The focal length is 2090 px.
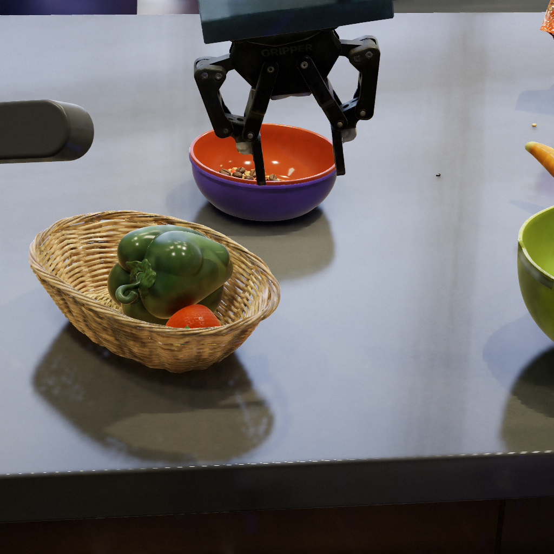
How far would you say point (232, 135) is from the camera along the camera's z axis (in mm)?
1579

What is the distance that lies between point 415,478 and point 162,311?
9.50 inches

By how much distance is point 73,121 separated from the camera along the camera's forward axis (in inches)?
42.01

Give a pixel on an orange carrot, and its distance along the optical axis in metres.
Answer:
(541,152), 1.890 metres

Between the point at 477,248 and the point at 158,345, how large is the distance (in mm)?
384

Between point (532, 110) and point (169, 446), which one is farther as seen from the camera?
point (532, 110)

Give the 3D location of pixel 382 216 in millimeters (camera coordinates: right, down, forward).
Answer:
(95, -54, 1880)

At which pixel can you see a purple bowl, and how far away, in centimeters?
(264, 199), 182.4 centimeters

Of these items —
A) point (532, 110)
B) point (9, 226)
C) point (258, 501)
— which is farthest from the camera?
point (532, 110)

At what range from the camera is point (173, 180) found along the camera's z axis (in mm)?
1931

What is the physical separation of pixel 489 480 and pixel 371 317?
0.224m

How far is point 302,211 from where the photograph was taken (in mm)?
1849

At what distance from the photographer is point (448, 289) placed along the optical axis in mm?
1753

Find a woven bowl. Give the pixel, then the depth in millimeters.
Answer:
[92, 303], 1569 millimeters

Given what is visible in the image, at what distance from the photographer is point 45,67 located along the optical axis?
7.142 ft

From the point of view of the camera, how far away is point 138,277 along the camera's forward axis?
1.616 m

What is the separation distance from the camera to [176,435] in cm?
152.0

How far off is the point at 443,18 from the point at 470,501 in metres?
0.929

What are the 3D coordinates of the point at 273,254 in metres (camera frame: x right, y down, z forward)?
(-0.003, -0.020, 1.800)

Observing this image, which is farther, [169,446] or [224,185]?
[224,185]
